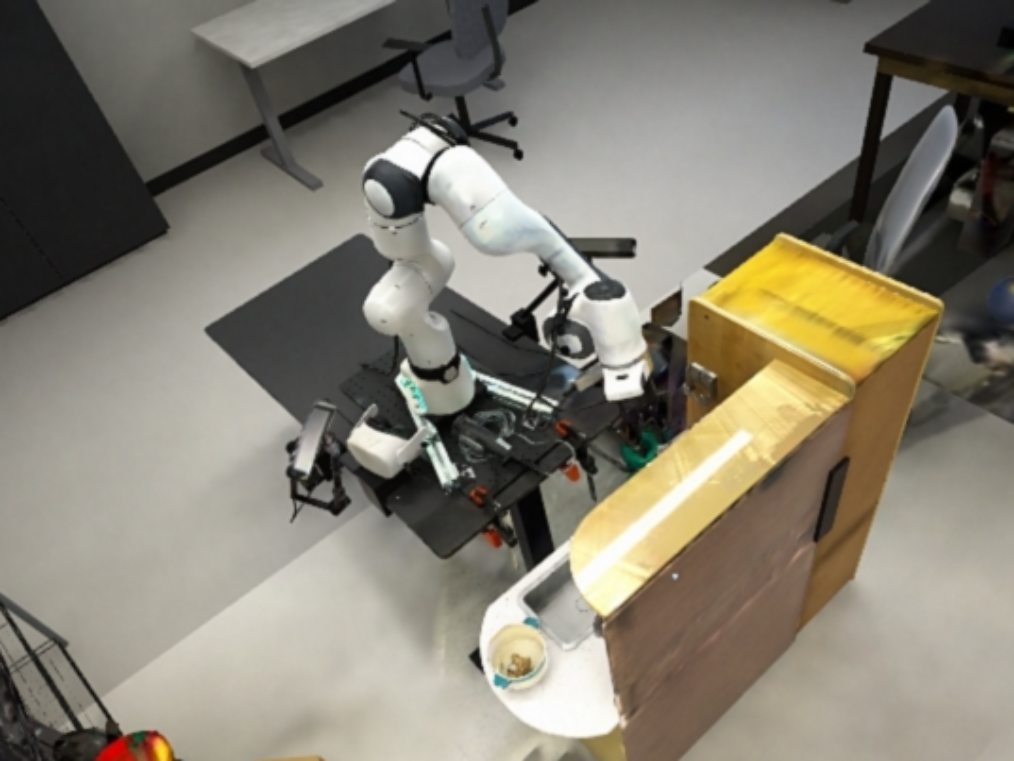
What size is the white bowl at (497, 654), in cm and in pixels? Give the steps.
Physical span ~ 13.5 cm
Edge pixels: (509, 625), (525, 686)
Span in pixels = sqrt((525 - 509)**2 + (686 - 625)**2) = 63 px
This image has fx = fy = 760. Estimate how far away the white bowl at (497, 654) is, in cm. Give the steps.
Distance from the camera = focal length * physical span / span in pixels = 760 * 13.5 / 63 = 162.9 cm
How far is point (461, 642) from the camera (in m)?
2.297
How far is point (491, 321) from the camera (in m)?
2.130
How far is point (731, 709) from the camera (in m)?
2.041
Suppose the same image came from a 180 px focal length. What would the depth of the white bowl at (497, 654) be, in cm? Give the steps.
Distance from the camera = focal length * physical span / span in pixels = 180 * 13.5 / 63 = 38.6 cm
